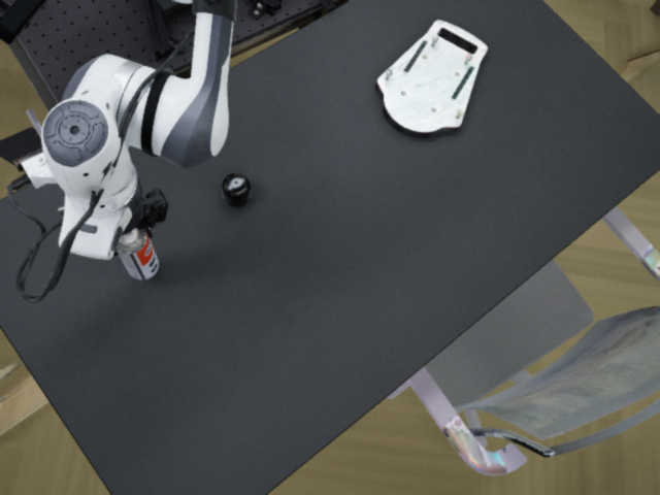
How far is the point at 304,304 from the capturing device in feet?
3.970

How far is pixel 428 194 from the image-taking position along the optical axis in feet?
4.325

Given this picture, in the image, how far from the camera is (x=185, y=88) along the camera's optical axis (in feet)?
2.561

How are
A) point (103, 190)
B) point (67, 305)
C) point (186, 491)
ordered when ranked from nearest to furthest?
point (103, 190)
point (186, 491)
point (67, 305)

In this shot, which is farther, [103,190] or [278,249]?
[278,249]

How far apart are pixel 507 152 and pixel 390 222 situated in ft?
0.970

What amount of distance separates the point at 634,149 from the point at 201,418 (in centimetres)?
101.0

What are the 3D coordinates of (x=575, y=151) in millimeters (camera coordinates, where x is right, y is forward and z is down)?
(500, 1394, -196)

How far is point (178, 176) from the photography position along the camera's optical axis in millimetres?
1270

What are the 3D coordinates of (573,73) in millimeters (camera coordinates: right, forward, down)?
(521, 1464, -371)

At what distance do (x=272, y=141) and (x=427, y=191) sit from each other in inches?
12.32

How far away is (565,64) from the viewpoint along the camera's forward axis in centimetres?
147.1

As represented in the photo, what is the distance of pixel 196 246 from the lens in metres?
1.225

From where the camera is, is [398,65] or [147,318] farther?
[398,65]

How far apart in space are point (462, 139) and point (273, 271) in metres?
0.472

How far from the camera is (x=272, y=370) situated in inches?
45.73

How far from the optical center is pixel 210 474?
42.94 inches
